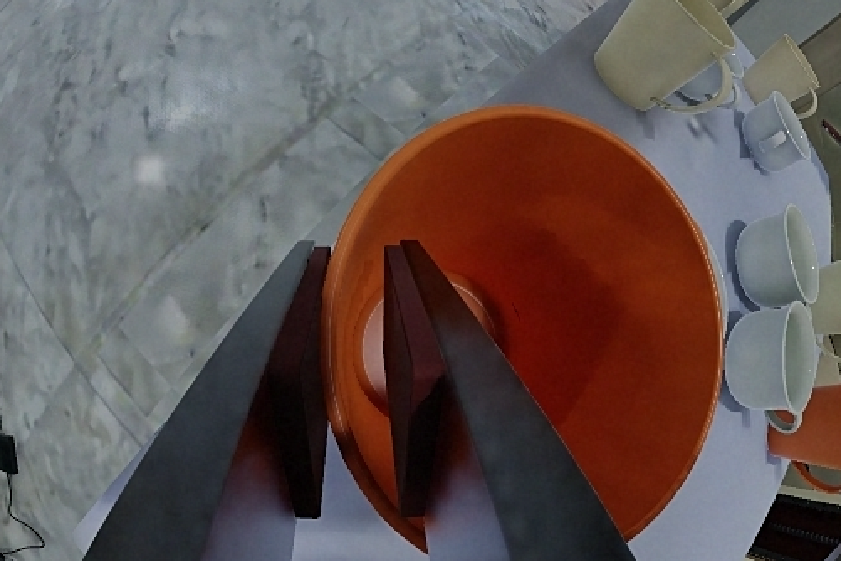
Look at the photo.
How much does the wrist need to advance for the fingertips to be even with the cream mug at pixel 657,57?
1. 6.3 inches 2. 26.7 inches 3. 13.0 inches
1

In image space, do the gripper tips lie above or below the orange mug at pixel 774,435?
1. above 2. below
1

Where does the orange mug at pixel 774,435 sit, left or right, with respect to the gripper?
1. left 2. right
2

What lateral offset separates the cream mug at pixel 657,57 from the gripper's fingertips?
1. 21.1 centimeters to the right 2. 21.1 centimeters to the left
1

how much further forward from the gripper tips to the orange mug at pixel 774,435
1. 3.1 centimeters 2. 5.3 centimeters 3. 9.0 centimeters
2

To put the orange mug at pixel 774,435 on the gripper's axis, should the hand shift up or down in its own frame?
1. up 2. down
2

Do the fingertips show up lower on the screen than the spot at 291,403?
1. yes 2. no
2

